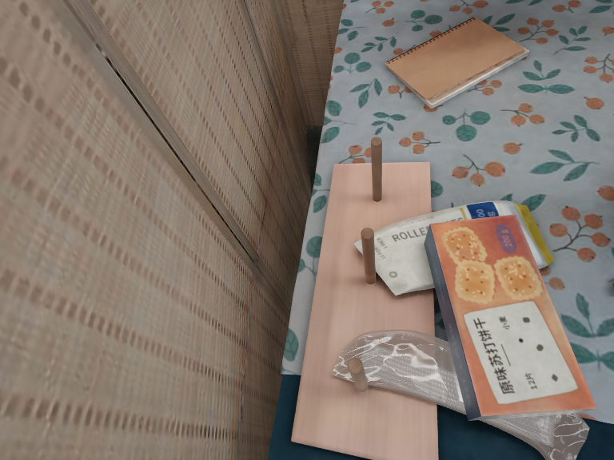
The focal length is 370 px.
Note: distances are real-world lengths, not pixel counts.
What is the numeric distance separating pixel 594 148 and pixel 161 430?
0.660 metres

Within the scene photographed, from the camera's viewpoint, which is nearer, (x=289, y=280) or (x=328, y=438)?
(x=328, y=438)

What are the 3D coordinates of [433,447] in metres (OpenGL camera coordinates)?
(0.130, -0.223, -0.381)

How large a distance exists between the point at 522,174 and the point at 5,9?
1.971 feet

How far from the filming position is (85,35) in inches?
13.45

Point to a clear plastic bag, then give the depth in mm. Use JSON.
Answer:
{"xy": [401, 358], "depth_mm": 410}

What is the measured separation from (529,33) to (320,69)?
0.875 metres

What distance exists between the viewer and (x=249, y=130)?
30.96 inches

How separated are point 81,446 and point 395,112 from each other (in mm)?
620

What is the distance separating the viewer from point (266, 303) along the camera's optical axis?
2.617 ft

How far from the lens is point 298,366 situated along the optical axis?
0.464m

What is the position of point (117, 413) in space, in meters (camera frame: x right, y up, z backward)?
(-0.149, -0.144, -0.293)

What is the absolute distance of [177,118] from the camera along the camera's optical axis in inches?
19.66

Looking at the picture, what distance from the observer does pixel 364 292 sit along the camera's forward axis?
0.481 m

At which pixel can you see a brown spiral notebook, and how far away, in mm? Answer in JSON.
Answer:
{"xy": [422, 70], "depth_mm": 681}

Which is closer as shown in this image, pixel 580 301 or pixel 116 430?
pixel 116 430

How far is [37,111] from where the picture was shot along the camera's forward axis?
27.2 centimetres

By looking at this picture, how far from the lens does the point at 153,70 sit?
0.451m

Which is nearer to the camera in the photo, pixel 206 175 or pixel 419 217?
pixel 419 217
